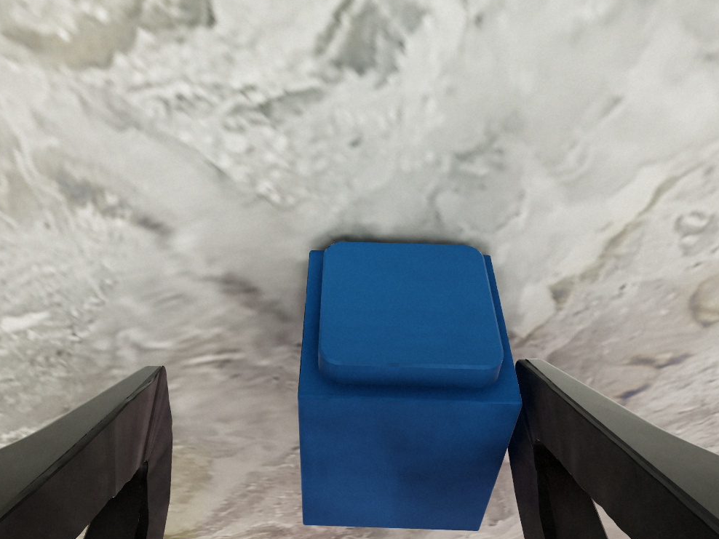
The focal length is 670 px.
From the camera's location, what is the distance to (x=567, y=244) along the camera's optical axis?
0.391 ft

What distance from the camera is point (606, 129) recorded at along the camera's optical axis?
103 millimetres

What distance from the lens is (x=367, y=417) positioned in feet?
0.320

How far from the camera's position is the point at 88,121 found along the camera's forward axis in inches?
4.00

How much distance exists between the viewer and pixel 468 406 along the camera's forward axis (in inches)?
3.76

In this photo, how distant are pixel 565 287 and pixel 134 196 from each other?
0.261ft

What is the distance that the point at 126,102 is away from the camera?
0.326ft

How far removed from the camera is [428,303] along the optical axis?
10.3 centimetres

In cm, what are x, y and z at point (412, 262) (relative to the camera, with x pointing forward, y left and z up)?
(10.9, -0.9, 0.1)

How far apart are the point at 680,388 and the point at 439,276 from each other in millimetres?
73

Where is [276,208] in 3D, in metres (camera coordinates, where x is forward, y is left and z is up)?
(0.113, 0.014, 0.010)

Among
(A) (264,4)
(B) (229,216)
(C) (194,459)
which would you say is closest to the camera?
(A) (264,4)

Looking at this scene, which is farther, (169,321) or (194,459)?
(194,459)

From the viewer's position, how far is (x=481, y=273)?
108mm

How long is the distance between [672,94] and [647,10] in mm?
14

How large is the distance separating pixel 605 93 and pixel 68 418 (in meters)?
0.086

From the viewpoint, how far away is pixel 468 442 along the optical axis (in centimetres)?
10.2

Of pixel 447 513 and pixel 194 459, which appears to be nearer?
pixel 447 513

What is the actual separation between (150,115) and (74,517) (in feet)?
0.196

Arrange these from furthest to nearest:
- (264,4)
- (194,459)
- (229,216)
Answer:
(194,459) → (229,216) → (264,4)

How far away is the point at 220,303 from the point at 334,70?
0.176 ft

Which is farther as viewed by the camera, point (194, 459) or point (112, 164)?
point (194, 459)

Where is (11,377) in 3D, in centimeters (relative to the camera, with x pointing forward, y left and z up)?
(14.5, 7.7, -2.4)
